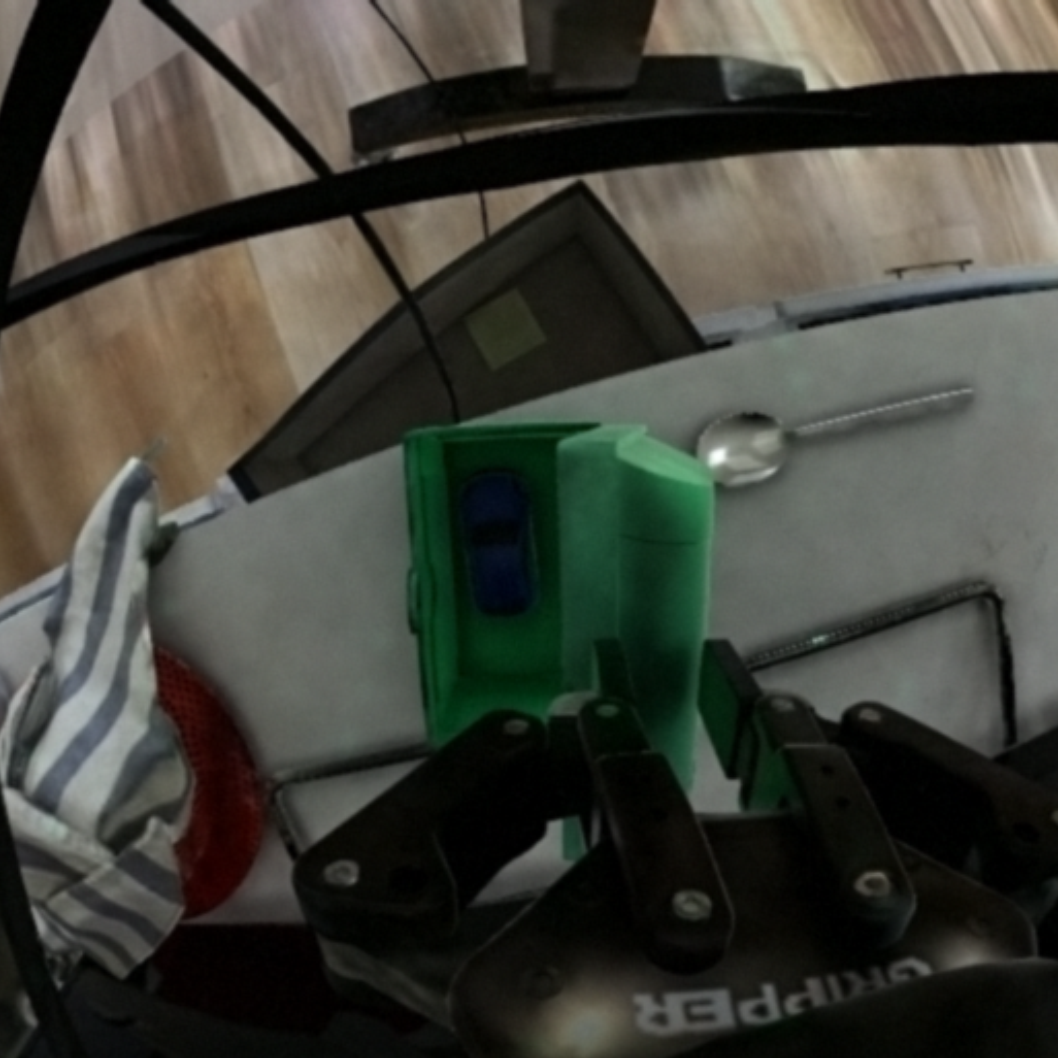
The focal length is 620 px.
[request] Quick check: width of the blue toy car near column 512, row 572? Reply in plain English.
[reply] About 3.2 centimeters across.
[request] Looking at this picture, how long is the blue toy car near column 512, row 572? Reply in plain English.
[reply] Best guess, 6.9 centimeters.
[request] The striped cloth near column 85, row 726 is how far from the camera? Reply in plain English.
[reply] About 28.1 centimeters.
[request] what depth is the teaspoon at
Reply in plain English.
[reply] Looks like 28.0 centimeters.
